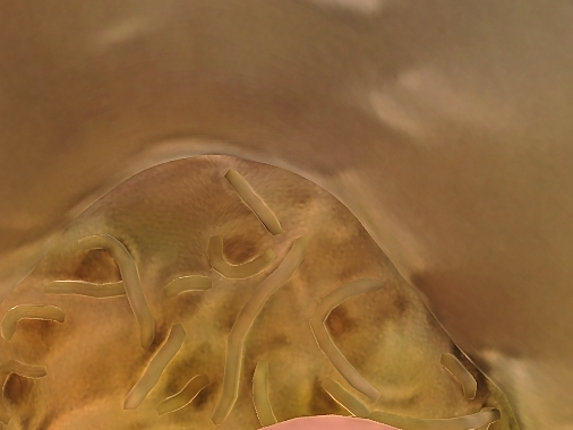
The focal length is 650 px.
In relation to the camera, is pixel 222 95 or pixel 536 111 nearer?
pixel 536 111

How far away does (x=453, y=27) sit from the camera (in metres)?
0.094

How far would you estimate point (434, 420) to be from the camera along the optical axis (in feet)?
0.470

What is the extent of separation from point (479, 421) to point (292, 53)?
9.1 cm

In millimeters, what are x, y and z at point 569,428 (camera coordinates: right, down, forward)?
(62, 47, 136)

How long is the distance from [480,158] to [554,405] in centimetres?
6.4

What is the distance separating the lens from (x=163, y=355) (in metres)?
0.142

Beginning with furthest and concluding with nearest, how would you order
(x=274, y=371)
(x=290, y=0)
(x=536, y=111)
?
(x=274, y=371), (x=290, y=0), (x=536, y=111)

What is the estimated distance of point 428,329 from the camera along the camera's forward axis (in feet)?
0.491

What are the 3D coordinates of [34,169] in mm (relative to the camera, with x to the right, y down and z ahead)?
(-54, -10, 144)

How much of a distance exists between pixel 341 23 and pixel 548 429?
0.334ft

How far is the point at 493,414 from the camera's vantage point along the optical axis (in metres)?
0.146

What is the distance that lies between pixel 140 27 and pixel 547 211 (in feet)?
0.276

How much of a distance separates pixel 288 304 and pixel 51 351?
2.25 inches

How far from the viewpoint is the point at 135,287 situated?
0.470 ft

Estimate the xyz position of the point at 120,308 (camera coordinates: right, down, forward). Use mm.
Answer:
(-37, 21, 147)

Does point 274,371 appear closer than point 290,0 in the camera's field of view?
No

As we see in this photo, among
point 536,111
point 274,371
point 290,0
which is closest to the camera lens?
point 536,111

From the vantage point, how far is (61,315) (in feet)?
0.497

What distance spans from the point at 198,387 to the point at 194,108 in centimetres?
6.3

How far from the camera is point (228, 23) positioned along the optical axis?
0.129m

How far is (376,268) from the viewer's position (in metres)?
0.150

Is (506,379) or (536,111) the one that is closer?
(536,111)
